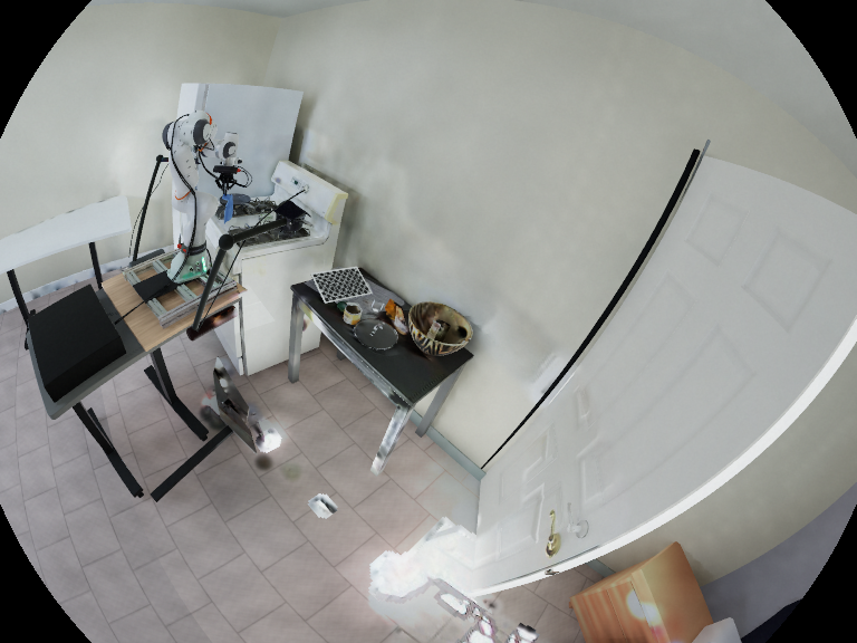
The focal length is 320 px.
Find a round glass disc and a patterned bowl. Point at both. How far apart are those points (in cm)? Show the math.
Round glass disc: at (379, 334), depth ≈ 145.8 cm
Patterned bowl: at (463, 330), depth ≈ 153.3 cm
Offset across the image ≈ 39.1 cm
Depth offset = 153.3 − 145.8 = 7.5 cm
Distance = √(offset across the image² + depth offset²) = √(39.1² + 7.5²) = 39.8 cm
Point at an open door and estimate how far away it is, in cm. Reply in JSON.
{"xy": [585, 365], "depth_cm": 121.8}
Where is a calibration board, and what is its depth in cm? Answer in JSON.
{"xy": [340, 290], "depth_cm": 163.1}
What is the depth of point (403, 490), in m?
1.645
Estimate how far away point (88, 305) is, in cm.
78.9
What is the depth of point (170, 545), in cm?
89.4
